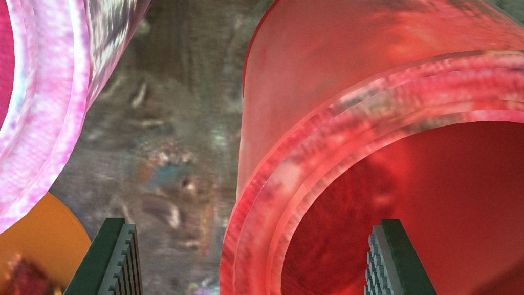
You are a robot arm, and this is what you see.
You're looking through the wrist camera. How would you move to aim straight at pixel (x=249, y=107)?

left 0.1 centimetres, up 2.1 centimetres

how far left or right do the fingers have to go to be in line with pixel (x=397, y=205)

right 4.5 centimetres

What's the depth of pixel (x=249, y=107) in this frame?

about 19.2 centimetres

